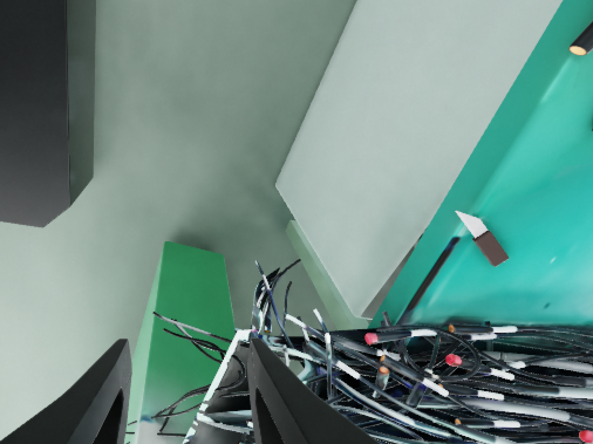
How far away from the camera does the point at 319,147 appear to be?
842 millimetres

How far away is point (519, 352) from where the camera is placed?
0.358m

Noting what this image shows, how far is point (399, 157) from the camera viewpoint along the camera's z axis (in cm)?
58.2

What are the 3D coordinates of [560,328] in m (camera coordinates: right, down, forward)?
(0.199, 0.096, 0.354)

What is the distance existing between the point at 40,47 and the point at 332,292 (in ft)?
2.312

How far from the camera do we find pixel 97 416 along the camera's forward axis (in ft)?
0.196

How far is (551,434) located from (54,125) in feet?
2.621

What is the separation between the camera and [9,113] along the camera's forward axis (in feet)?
1.813

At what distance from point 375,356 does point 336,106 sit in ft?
2.014

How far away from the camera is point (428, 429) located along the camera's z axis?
0.306 m

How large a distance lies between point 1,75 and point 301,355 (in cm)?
68.5

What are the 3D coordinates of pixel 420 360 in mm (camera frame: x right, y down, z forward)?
(90, 119, 315)

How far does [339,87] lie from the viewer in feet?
2.795

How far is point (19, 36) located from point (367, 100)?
1.996ft

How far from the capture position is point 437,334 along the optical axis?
0.320 m

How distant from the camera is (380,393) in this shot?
0.978 feet

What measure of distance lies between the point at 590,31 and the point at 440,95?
0.329 m

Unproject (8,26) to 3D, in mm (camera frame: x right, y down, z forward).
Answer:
(-482, -325, 515)
